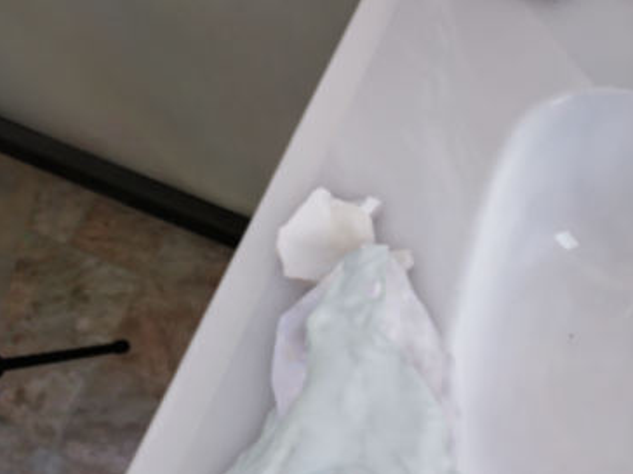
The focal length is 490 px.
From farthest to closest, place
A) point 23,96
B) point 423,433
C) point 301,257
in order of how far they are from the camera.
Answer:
point 23,96 → point 301,257 → point 423,433

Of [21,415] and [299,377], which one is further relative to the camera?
[21,415]

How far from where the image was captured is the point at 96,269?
1.133 meters

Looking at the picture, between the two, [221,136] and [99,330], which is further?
[99,330]

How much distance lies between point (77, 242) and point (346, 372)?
1.119 meters

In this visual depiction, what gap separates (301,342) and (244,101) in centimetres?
52.4

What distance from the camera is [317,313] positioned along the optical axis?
0.634 ft

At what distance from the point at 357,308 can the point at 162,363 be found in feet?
3.123

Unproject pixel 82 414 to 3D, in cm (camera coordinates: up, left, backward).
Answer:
(-37.3, 48.3, -100.7)

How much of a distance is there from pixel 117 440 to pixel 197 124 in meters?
0.659

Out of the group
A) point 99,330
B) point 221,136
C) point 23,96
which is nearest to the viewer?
point 221,136

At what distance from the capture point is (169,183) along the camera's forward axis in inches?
42.43

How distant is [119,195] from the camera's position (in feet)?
3.938

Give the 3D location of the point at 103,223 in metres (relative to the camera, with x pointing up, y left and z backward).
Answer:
(0.022, 0.486, -1.179)

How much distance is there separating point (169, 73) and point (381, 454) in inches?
24.78

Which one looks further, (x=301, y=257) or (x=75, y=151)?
(x=75, y=151)

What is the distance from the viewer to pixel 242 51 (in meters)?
0.584

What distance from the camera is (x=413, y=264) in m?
0.226

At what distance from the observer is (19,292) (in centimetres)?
111.4

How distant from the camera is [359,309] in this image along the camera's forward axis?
195 mm

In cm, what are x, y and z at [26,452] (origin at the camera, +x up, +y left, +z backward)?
(-44.1, 58.4, -97.9)

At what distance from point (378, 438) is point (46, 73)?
2.893 ft

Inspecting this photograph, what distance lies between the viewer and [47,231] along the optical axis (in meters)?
1.171
